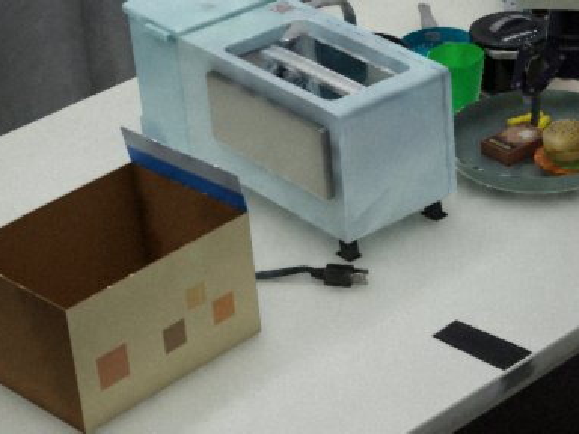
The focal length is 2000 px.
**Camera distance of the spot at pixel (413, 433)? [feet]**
6.9

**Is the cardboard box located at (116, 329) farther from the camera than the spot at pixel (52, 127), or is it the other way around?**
spot at pixel (52, 127)

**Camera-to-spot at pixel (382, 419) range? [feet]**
7.0

